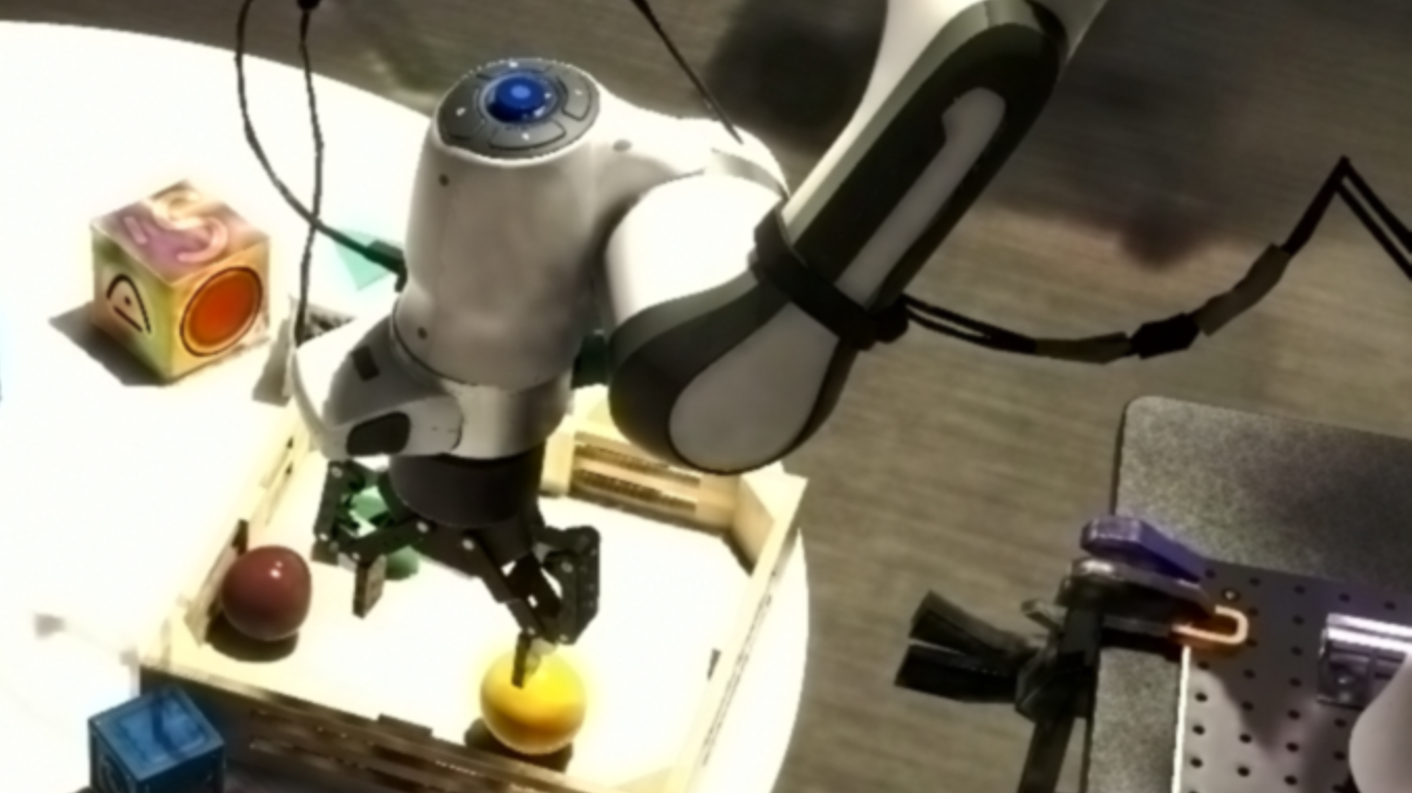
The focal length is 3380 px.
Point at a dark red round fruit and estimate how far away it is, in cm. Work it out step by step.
Pixel: (264, 604)
Opposite edges: (266, 545), (266, 640)
Span in pixels = 640 - 545 = 95 px
Actual span ~ 5.3 cm
Distance from the camera = focal length * actual span / span in pixels = 3380 * 5.3 / 95 = 188.6 cm
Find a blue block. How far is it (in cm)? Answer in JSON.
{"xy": [161, 754], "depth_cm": 176.3}
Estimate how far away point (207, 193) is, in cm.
204.3
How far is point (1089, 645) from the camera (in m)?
1.904
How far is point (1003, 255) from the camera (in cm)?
333.4
